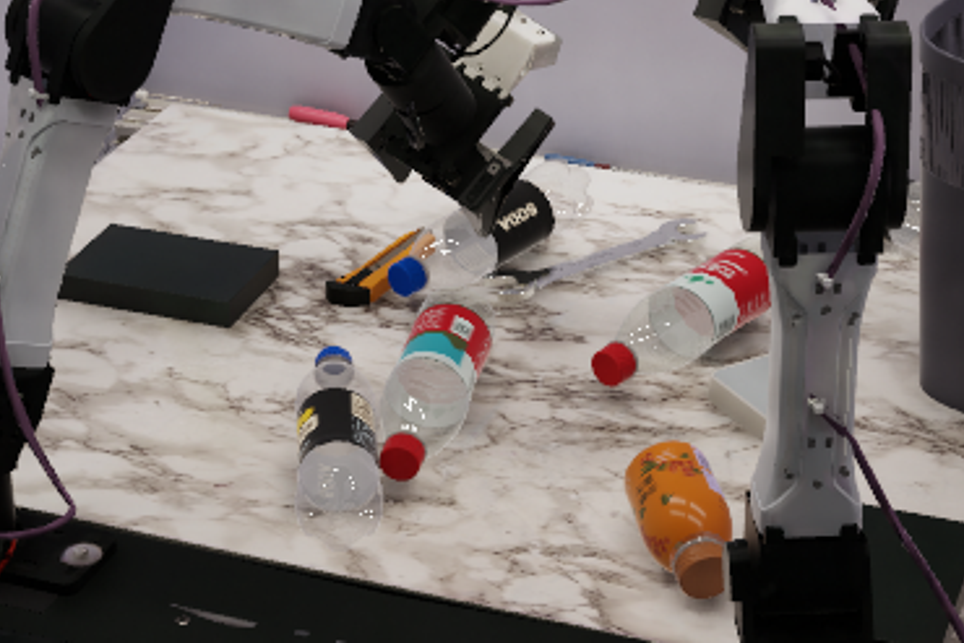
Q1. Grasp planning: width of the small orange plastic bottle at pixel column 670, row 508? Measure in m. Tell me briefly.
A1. About 0.06 m across.

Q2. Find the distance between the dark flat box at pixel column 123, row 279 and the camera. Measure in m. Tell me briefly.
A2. 2.14 m from the camera.

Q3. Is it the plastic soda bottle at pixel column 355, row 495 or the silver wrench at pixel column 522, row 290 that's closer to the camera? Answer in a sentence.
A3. The plastic soda bottle is closer to the camera.

